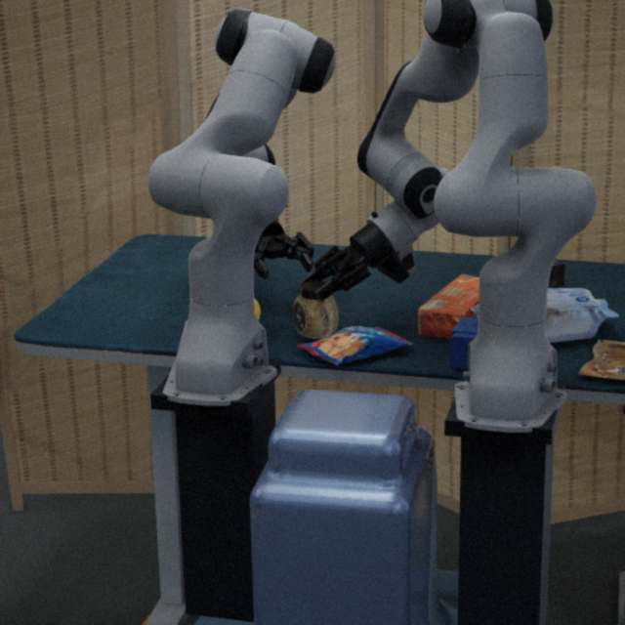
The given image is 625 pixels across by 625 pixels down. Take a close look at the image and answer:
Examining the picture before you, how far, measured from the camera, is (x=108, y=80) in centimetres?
343.8

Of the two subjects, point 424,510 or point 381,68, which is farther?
point 381,68

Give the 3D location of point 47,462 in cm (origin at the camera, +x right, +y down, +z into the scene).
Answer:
(-66.5, 37.6, 377.3)

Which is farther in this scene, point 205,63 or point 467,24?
point 205,63

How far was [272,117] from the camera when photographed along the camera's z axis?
100.03 inches

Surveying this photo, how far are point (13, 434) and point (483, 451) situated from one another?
1.62 m

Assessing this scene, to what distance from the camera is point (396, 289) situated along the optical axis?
3090 millimetres

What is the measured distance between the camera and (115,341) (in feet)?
9.31

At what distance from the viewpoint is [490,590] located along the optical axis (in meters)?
2.57

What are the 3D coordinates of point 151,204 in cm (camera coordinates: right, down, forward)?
(-37.8, -25.4, 354.4)

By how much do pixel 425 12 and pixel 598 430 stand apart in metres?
1.43

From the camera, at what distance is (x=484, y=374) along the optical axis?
7.894 ft

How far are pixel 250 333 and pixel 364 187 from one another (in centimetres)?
112.1

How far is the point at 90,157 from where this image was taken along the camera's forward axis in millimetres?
3497

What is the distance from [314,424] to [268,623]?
0.33 meters

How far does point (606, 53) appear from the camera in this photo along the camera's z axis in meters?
3.26

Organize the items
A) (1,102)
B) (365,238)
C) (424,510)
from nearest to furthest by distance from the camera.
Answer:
(424,510)
(365,238)
(1,102)
